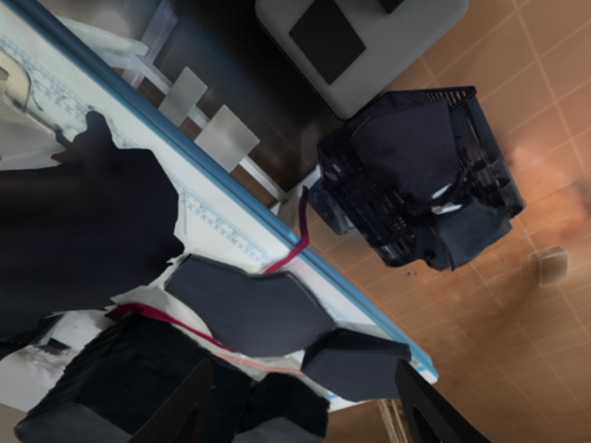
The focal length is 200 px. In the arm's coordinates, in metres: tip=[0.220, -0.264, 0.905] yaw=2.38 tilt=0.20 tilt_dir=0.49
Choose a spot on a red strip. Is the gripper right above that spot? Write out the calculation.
Red strip: pixel (277, 264)
Going straight down, the gripper lands at: (309, 124)
Gap right in the image ≈ -0.039 m
Gap up in the image ≈ -0.088 m
Image right, in the arm's axes = (cos(yaw), sin(yaw)) = (cos(2.38), sin(2.38)) = (-0.724, 0.690)
Image up, in the arm's axes = (-sin(yaw), cos(yaw)) = (-0.690, -0.724)
Move = gap right × image right + gap up × image up = -0.039 × (-0.724, 0.690) + (-0.088) × (-0.690, -0.724) = (0.089, 0.037) m
Target = tip + move = (0.220, -0.264) + (0.089, 0.037) = (0.309, -0.227) m
Length of the move = √(0.089² + 0.037²) = 0.096 m
Lined up (within 0.02 m)? 0.096 ≥ 0.02, so no
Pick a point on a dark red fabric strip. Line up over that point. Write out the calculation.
Dark red fabric strip: pixel (121, 310)
Going straight down, the gripper lands at: (309, 124)
Gap right in the image ≈ -0.310 m
Gap up in the image ≈ -0.208 m
Image right, in the arm's axes = (cos(yaw), sin(yaw)) = (cos(2.38), sin(2.38)) = (-0.724, 0.690)
Image up, in the arm's axes = (-sin(yaw), cos(yaw)) = (-0.690, -0.724)
Move = gap right × image right + gap up × image up = -0.310 × (-0.724, 0.690) + (-0.208) × (-0.690, -0.724) = (0.368, -0.063) m
Target = tip + move = (0.220, -0.264) + (0.368, -0.063) = (0.588, -0.327) m
Length of the move = √(0.368² + (-0.063)²) = 0.373 m
Lined up already (within 0.02 m)? 0.373 ≥ 0.02, so no
